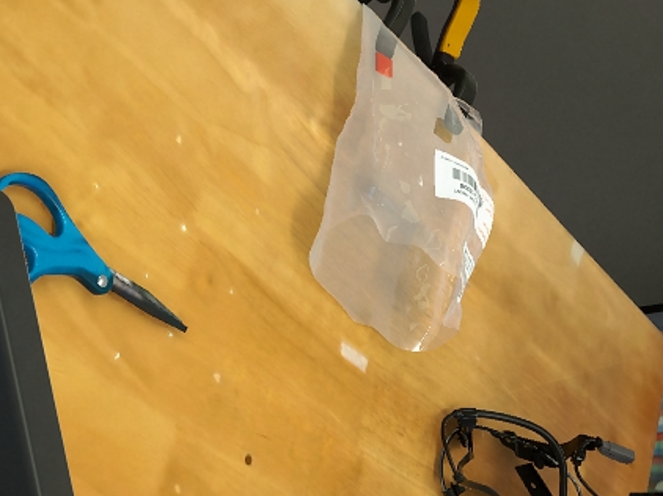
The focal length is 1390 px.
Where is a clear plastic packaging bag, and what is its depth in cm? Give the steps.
Position in the image: (390, 212)
Edges: (380, 333), (436, 75)
Size in pixels = √((436 - 380)² + (333 - 75)²) = 264 px
Physical size ≈ 24.1 cm
Depth = focal length × physical size / size in pixels = 1390 × 24.1 / 264 = 126.9 cm
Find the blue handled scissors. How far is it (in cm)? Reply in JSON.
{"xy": [71, 255], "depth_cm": 99.4}
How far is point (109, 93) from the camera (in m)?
1.048
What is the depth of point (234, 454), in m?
1.128
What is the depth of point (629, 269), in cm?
208.7
